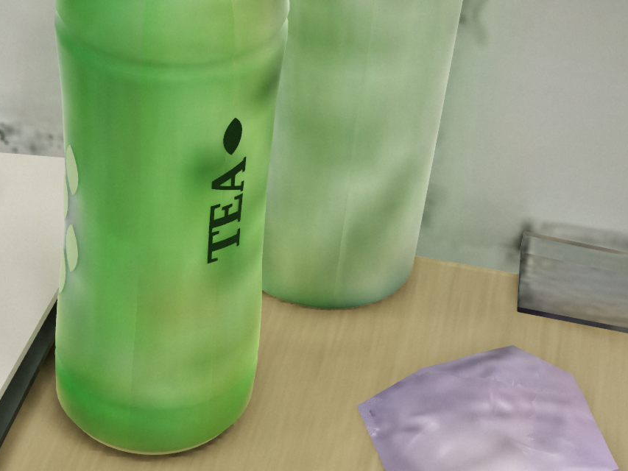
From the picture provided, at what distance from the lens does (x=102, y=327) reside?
500 mm

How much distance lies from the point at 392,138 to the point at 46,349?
0.450ft

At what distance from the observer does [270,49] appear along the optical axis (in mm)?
459

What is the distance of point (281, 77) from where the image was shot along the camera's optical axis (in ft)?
1.806

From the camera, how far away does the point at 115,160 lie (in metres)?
0.464

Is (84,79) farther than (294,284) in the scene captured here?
No

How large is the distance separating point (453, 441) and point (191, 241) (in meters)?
0.122

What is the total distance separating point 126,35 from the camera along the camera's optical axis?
0.438m

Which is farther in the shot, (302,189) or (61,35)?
(302,189)

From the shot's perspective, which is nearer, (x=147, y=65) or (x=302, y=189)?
(x=147, y=65)

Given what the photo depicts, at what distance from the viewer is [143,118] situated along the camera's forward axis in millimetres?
452

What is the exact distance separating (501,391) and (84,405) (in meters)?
0.142

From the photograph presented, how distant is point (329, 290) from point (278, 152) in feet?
0.188

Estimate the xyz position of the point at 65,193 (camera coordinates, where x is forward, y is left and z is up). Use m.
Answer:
(0.493, 0.074, 0.012)

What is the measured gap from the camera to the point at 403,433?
54.2cm

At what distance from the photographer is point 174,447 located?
52.4cm

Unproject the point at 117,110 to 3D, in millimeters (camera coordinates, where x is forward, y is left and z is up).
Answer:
(453, 54, 34)
